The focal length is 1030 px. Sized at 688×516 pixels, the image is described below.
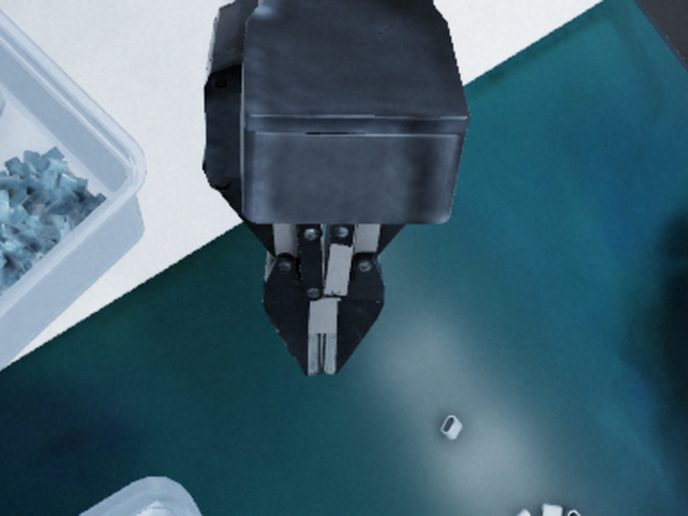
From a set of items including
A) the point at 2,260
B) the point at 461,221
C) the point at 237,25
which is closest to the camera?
the point at 237,25

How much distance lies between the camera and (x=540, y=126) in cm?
60.5

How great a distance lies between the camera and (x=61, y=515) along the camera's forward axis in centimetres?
54.7

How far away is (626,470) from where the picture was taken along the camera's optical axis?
55.6cm

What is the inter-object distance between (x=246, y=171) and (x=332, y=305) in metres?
0.17

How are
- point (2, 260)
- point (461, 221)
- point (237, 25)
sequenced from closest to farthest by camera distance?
1. point (237, 25)
2. point (2, 260)
3. point (461, 221)

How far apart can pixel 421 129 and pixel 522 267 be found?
0.38 meters

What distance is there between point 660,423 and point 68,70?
0.39m

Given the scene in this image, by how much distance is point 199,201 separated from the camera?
0.59 meters

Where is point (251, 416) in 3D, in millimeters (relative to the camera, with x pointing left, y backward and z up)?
(50, -561, -86)

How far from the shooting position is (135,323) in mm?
573

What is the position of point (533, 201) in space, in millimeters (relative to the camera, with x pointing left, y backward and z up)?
(-109, -594, 32)

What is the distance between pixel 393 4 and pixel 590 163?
371 mm

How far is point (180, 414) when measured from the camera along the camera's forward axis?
0.56 metres

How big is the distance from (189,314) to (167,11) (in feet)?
0.61

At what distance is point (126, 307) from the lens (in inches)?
22.66

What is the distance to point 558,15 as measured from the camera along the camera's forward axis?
62.1cm

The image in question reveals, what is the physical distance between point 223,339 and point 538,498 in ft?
0.63

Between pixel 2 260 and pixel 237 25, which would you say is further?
pixel 2 260

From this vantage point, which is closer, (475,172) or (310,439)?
(310,439)

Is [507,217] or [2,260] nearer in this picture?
[2,260]

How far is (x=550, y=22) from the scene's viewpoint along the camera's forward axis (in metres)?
0.62

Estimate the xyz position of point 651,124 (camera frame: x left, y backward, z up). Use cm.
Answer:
(-18.0, -60.6, 7.8)
